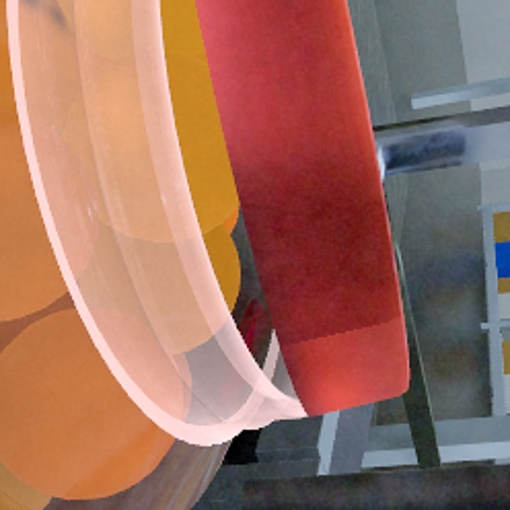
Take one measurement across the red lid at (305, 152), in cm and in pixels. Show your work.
Real span ≈ 2.1 cm
Endpoints: (230, 168), (373, 139)
Span in pixels = √((373 − 230)² + (168 − 139)²) = 146 px
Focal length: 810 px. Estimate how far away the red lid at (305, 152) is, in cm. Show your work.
Distance = focal length × real span / span in pixels = 810 × 2.1 / 146 = 11.7 cm
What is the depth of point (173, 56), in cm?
16.3
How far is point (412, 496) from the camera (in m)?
0.347
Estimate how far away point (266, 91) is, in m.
0.115
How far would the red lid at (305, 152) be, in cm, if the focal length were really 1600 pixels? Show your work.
Distance = focal length × real span / span in pixels = 1600 × 2.1 / 146 = 23.0 cm
